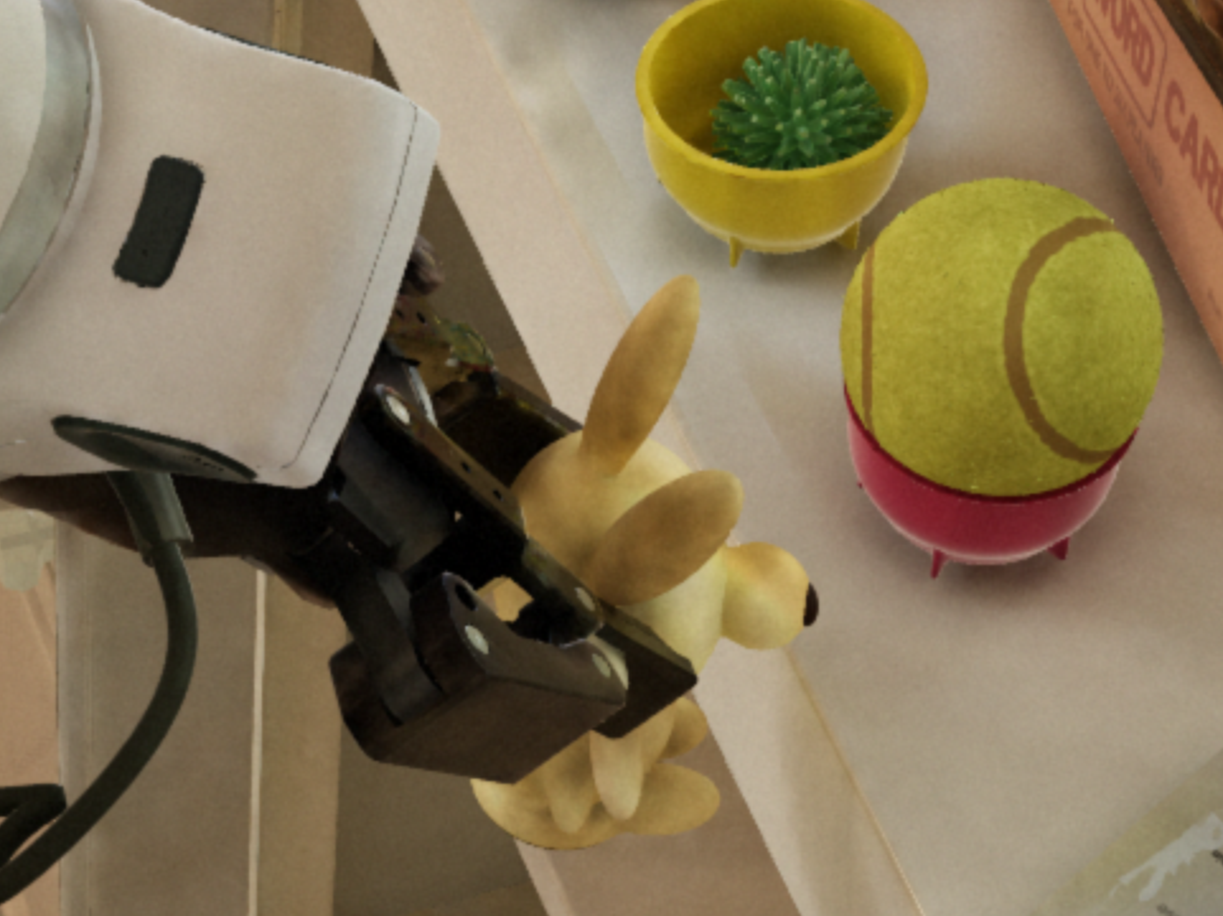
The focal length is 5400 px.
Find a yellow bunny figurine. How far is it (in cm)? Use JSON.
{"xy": [606, 471], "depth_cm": 101.5}
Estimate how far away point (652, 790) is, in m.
1.069
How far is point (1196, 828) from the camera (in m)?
1.053
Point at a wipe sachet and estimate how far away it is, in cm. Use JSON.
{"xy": [1201, 907], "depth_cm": 103.9}
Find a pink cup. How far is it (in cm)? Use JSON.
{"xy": [1005, 538], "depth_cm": 107.2}
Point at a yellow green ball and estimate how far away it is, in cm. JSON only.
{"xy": [1036, 370], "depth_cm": 103.8}
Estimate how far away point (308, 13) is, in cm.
147.3
